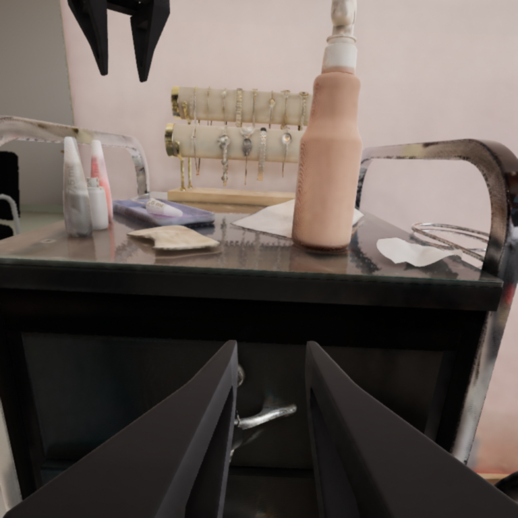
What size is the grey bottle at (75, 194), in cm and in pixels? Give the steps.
Physical span ~ 8.8 cm
Edges: (70, 136), (80, 238)
Apparent span = sqrt((80 - 70)**2 + (238 - 136)**2) = 102 px
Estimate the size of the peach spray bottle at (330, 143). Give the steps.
Physical span ~ 14.7 cm
Edges: (317, 250), (340, 72)
Apparent span = sqrt((340 - 317)**2 + (250 - 72)**2) = 179 px
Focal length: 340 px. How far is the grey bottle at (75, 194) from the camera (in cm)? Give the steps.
Depth = focal length * physical span / apparent span = 340 * 8.8 / 102 = 29.3 cm
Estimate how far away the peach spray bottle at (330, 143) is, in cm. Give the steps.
Depth = focal length * physical span / apparent span = 340 * 14.7 / 179 = 27.9 cm
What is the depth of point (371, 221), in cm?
48.0
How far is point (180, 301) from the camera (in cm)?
26.9
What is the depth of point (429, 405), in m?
0.30
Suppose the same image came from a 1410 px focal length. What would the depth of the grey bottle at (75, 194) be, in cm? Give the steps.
Depth = focal length * physical span / apparent span = 1410 * 8.8 / 102 = 121.6 cm
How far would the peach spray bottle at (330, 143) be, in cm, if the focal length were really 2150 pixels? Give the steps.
Depth = focal length * physical span / apparent span = 2150 * 14.7 / 179 = 176.6 cm
